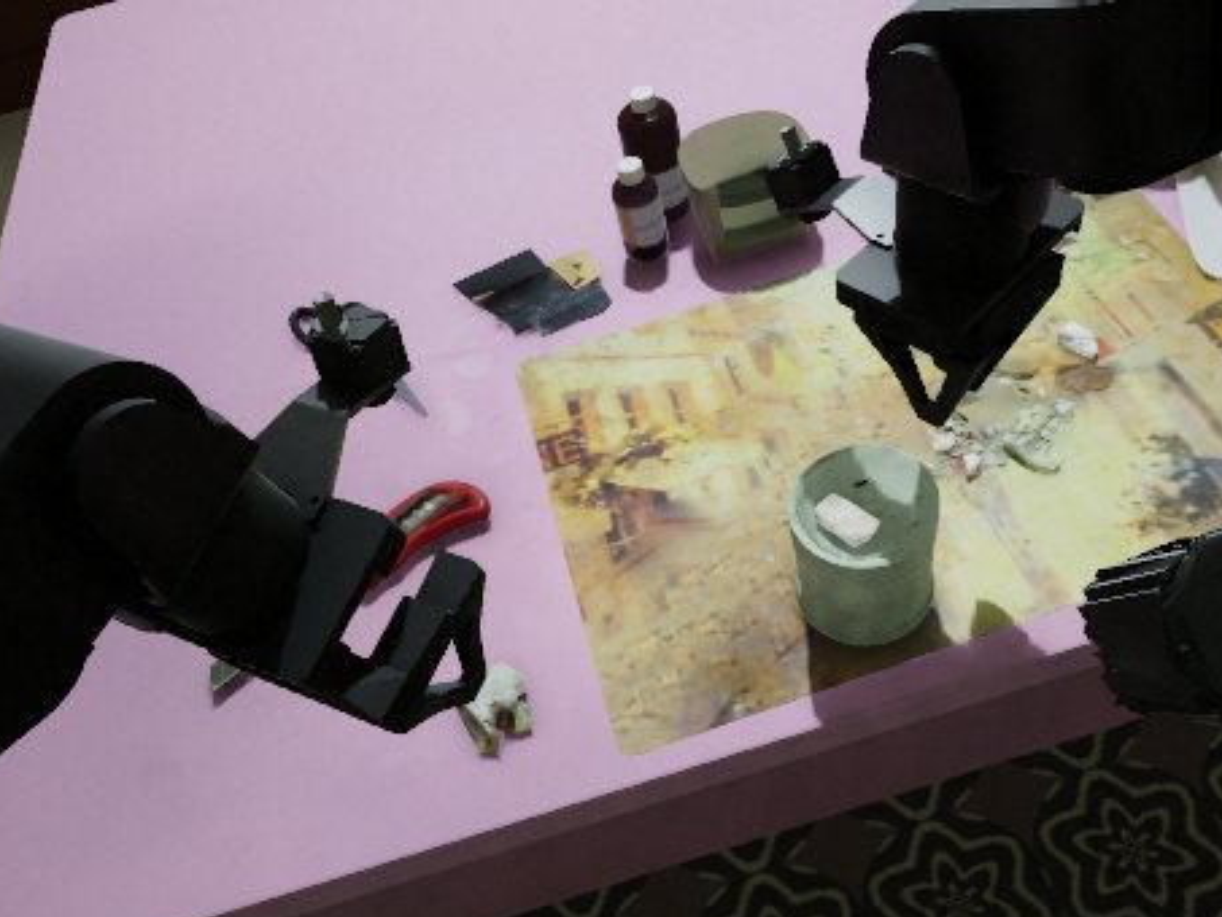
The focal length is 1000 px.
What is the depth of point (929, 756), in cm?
60.6
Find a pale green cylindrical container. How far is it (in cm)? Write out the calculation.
Position in the image: (859, 589)
Edge pixels: (864, 445), (864, 644)
Apparent size = 644 - 445 = 199 px
Actual size ~ 10.9 cm
Distance from the camera = focal length * actual size / apparent size = 1000 * 10.9 / 199 = 54.8 cm
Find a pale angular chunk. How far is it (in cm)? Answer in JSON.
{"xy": [478, 718], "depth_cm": 55.5}
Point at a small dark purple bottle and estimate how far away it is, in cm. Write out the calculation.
Position in the image: (646, 203)
Edge pixels: (633, 184), (649, 261)
Apparent size = sqrt((649 - 633)**2 + (261 - 184)**2) = 79 px
Actual size ~ 6.0 cm
Distance from the camera = focal length * actual size / apparent size = 1000 * 6.0 / 79 = 75.9 cm
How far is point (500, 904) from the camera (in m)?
0.609
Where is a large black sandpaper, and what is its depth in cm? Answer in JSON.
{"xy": [500, 298], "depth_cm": 77.4}
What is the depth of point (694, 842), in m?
0.614
